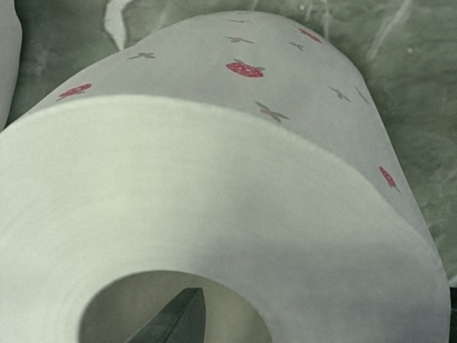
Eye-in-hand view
(1) To center the gripper on pixel (440, 131), go left or right?
Solution: Right.
(2) Tell me whether the jaws would still fall short of pixel (440, 131) once pushed 18 centimeters along their axis. True or false?
Solution: False.
